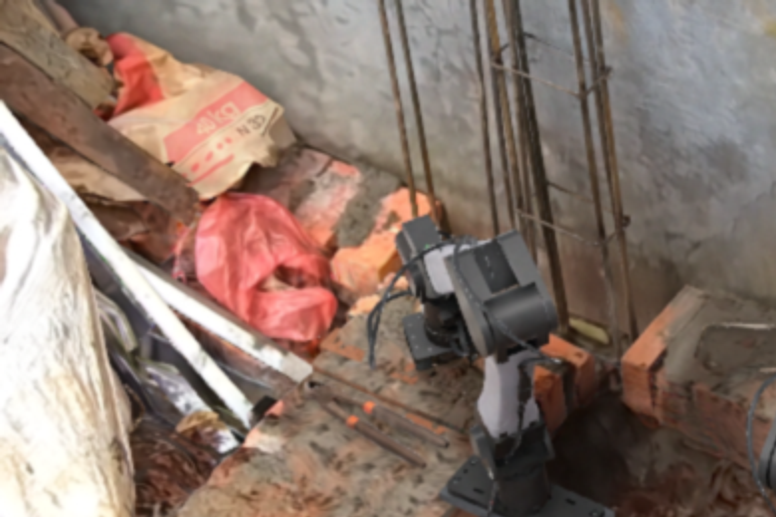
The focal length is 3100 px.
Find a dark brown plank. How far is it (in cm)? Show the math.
Position in the image: (70, 122)
Edges: (80, 156), (104, 121)
Size in the image = sqrt((104 - 80)**2 + (156 - 121)**2) = 42 px
Actual size ~ 6.1 cm
Depth = focal length * actual size / size in the image = 3100 * 6.1 / 42 = 450.2 cm
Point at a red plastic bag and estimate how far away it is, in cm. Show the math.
Position in the image: (273, 261)
Edges: (206, 208), (327, 329)
Size in the image = sqrt((327 - 206)**2 + (329 - 208)**2) = 171 px
Actual size ~ 23.5 cm
Depth = focal length * actual size / size in the image = 3100 * 23.5 / 171 = 426.0 cm
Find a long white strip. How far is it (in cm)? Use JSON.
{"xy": [239, 408], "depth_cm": 413.0}
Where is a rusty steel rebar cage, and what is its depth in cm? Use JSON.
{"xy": [603, 74], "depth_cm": 385.9}
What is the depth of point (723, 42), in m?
3.75
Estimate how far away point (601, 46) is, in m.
3.83
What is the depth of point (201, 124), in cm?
428.0
